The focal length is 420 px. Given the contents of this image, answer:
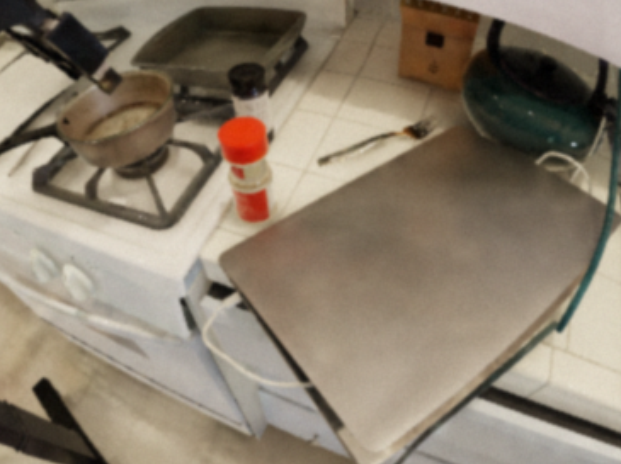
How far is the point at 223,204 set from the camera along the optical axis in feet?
1.539

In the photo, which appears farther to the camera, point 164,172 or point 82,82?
point 82,82

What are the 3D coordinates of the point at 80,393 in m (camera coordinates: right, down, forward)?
(-0.766, 0.540, 1.194)

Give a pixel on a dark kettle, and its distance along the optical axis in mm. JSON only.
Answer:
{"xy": [557, 77], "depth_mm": 456}

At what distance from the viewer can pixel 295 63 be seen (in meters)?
0.663

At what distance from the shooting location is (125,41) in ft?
2.576

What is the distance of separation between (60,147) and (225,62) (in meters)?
0.293

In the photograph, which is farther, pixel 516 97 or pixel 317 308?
pixel 516 97

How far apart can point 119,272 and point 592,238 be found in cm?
50.3

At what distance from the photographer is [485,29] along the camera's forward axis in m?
0.702

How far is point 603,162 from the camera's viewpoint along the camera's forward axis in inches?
20.59

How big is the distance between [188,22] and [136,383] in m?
1.096

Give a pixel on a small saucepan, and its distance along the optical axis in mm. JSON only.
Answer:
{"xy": [136, 109], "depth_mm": 559}

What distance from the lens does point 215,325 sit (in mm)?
473

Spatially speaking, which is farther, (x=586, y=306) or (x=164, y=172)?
(x=164, y=172)

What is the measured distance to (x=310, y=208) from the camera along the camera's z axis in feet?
1.438

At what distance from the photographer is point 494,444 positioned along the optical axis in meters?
0.426

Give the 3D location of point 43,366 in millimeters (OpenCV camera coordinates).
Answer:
(-955, 474, 1245)

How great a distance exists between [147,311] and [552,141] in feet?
1.740
